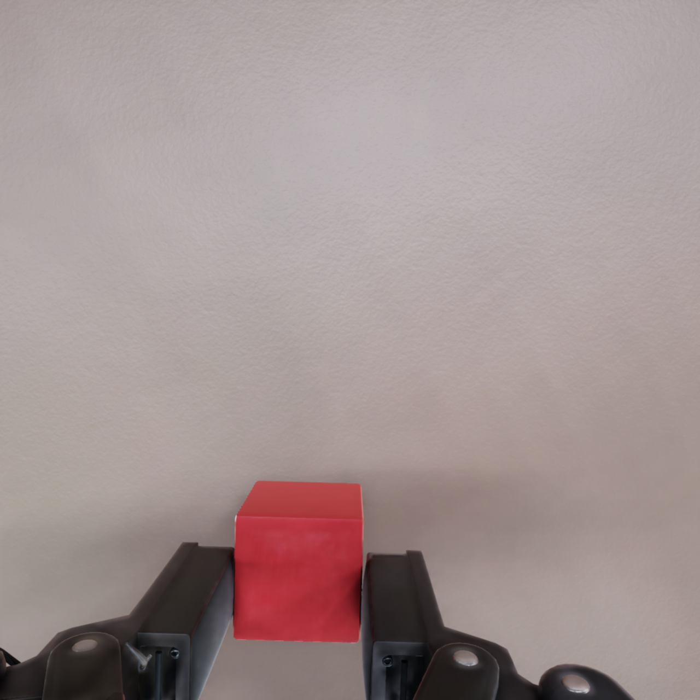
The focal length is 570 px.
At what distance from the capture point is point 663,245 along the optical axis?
8.46 inches

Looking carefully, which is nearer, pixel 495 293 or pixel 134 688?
pixel 134 688

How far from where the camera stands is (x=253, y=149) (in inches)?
8.38

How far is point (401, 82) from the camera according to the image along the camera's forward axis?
21.2 centimetres

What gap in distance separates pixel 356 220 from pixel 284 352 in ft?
0.184

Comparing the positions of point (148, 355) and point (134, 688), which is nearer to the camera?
point (134, 688)

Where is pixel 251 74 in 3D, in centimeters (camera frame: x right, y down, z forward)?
(-3.6, -10.1, 21.1)

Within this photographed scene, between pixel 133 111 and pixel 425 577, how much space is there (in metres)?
0.188

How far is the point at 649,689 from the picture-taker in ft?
0.737

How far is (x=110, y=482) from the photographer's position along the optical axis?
22.0cm

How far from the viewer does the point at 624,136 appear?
21.3cm

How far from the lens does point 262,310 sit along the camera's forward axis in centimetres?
21.6

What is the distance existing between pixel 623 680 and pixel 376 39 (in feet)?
0.859

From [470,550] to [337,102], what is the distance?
0.579 ft

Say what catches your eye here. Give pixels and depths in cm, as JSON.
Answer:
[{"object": "red block", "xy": [279, 521], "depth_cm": 15.4}]

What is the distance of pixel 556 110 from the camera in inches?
8.35

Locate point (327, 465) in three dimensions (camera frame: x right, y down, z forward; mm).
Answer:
(-8, 44, 220)

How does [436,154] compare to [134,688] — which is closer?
[134,688]
